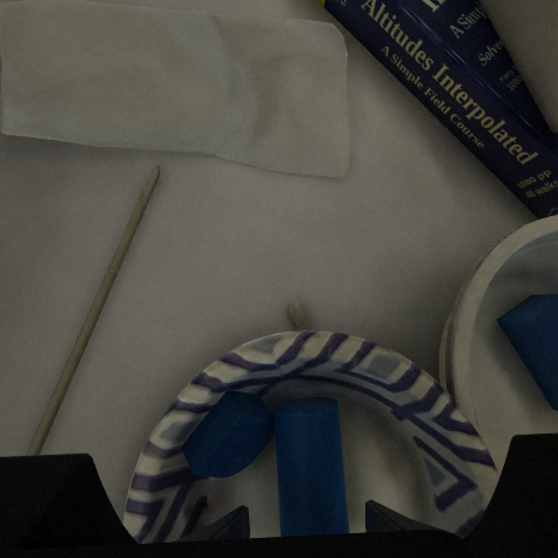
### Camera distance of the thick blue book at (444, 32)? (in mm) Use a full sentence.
From where the picture was taken, the thick blue book at (444, 32) is about 198 mm away.

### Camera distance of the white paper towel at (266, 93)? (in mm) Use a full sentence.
From where the picture was taken, the white paper towel at (266, 93) is about 217 mm away.

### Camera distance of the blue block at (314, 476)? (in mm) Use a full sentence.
From where the picture was taken, the blue block at (314, 476) is about 164 mm away.

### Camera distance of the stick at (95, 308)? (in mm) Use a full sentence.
From where the picture was taken, the stick at (95, 308) is about 196 mm away.

